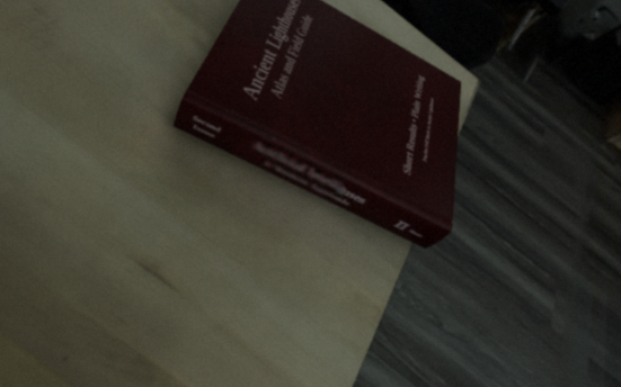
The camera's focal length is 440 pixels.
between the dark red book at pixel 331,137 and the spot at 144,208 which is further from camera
the dark red book at pixel 331,137

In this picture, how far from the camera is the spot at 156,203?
about 31.1 cm

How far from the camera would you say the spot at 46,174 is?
about 28.7 cm

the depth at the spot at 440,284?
about 154.4 cm

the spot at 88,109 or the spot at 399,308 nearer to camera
the spot at 88,109

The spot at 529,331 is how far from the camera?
about 162.5 cm

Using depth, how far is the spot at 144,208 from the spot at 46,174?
about 6.5 cm

